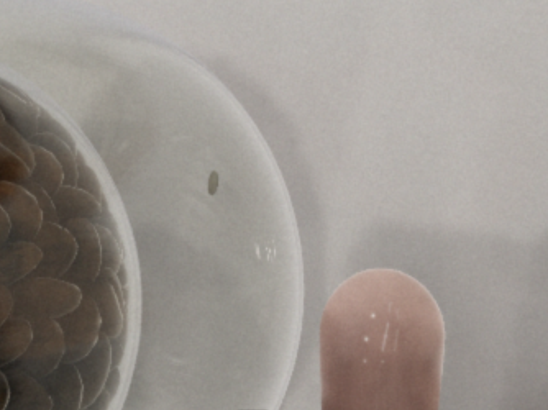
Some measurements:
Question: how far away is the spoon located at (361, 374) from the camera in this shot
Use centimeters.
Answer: 8.7cm

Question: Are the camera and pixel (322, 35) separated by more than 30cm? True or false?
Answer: false

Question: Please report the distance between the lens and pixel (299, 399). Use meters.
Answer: 0.164m

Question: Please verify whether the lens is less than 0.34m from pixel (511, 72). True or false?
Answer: true

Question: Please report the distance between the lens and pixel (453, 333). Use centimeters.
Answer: 14.3cm

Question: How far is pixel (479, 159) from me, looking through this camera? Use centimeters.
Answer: 14.0cm

